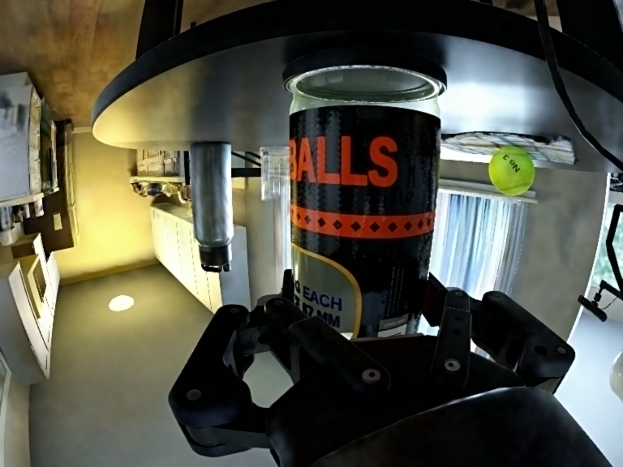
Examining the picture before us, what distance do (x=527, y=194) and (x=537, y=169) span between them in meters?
0.119

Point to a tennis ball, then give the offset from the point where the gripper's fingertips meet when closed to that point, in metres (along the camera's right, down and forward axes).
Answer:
(517, 180), offset (0.228, -0.095, 0.100)

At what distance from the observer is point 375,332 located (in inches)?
4.64

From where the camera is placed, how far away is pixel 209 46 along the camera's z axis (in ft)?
0.302

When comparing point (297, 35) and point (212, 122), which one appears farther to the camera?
point (212, 122)

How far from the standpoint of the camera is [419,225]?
0.109 meters

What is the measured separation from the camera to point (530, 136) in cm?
20.2

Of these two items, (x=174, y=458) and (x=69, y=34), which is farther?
(x=174, y=458)

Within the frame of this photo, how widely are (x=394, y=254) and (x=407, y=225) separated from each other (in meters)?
0.013

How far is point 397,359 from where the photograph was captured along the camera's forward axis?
0.271 ft

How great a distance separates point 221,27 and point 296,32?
0.114 feet

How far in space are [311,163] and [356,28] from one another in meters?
0.056

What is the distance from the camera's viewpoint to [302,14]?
0.078 metres

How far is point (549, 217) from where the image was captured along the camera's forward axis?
88.2cm

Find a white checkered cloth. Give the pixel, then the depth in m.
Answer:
(487, 142), 0.304 m

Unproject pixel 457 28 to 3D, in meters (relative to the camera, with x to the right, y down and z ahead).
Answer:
(0.050, -0.070, 0.067)

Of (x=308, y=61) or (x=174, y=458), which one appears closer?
(x=308, y=61)

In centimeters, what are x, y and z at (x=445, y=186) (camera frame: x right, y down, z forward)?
(63.5, -22.5, 119.2)

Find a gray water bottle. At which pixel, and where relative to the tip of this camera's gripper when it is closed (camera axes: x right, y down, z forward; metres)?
(203, 167), offset (-0.233, -0.156, 0.322)

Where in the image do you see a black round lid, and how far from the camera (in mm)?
[368,56], 84 mm

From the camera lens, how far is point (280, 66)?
0.387ft
